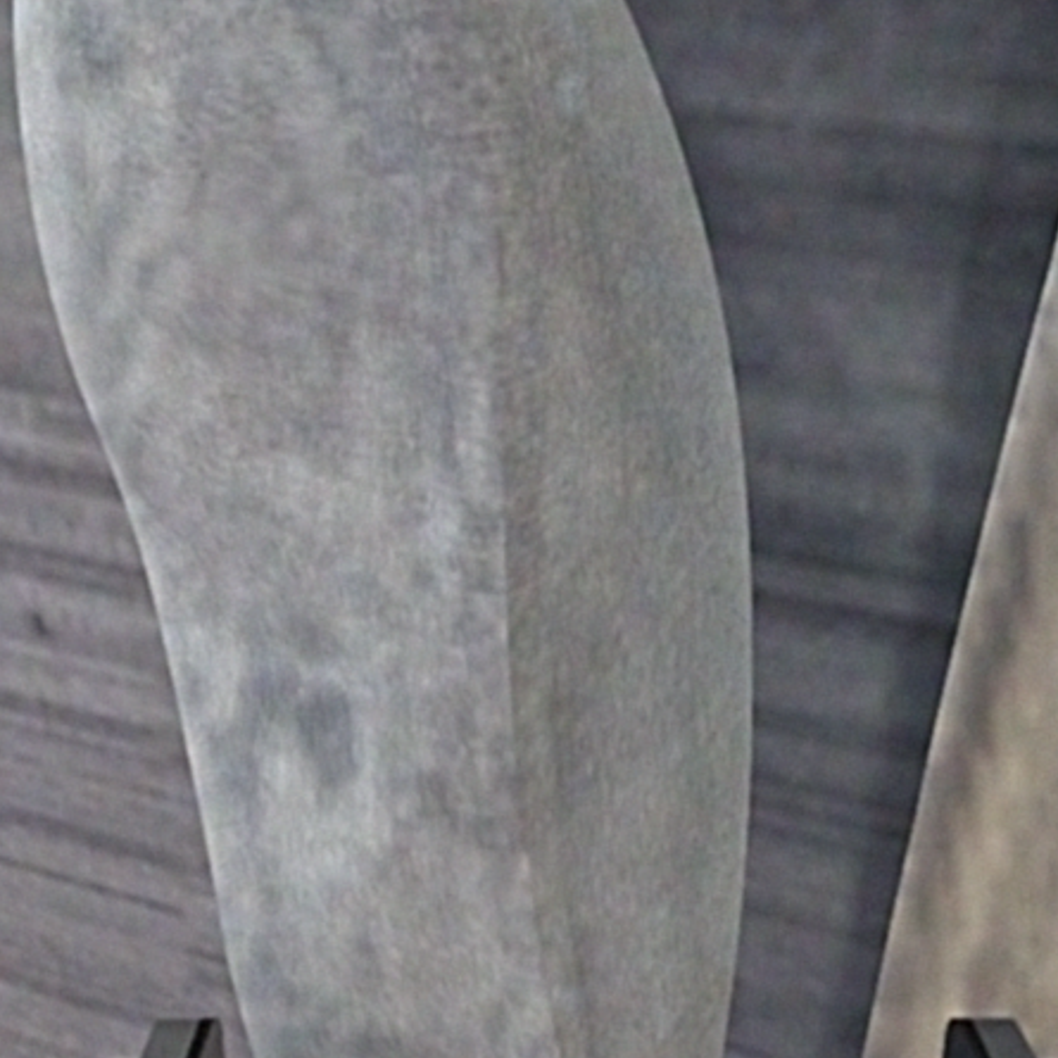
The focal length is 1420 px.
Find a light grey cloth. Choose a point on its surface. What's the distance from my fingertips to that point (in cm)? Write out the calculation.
Where the fingertips would meet: at (581, 1050), depth ≈ 17.6 cm
Light grey cloth: at (388, 728), depth ≈ 21.4 cm
Forward = object depth − fingertip depth = 21.4 − 17.6 = 3.8 cm
Right of the fingertips ≈ -2.8 cm
Down from the fingertips ≈ -3.8 cm
Straight-line distance = √(forward² + right² + down²) = √(3.8² + (-2.8)² + (-3.8)²) = 6.1 cm
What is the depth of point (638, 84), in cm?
20.6
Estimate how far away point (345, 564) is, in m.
0.203
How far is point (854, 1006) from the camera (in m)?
0.665
